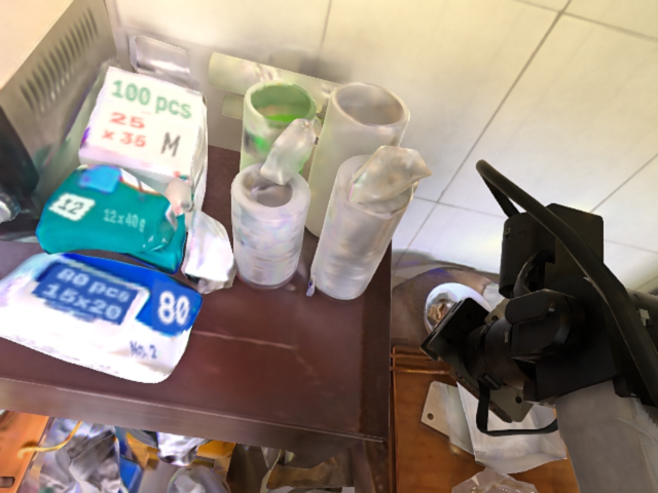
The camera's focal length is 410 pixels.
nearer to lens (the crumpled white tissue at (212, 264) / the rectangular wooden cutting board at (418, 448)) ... The crumpled white tissue
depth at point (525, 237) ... 0.307 meters
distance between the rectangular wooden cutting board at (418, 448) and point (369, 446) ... 0.074 meters
